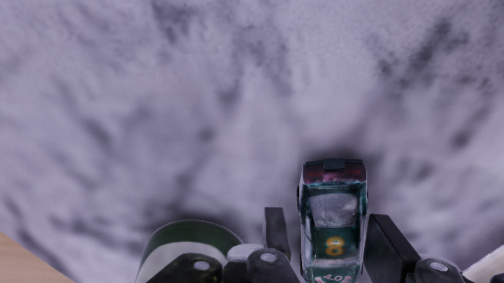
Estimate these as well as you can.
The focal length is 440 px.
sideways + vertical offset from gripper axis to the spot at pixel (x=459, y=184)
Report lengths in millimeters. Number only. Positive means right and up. (54, 17)
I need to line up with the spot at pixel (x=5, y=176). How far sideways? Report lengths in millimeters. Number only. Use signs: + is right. -130
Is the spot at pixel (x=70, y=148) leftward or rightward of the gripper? left
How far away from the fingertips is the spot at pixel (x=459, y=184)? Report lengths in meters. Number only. 0.058
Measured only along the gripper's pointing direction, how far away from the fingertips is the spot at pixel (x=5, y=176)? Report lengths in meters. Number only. 0.018
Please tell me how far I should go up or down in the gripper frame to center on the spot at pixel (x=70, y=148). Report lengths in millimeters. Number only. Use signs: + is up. 31
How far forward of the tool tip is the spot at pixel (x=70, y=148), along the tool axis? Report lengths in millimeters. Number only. 11
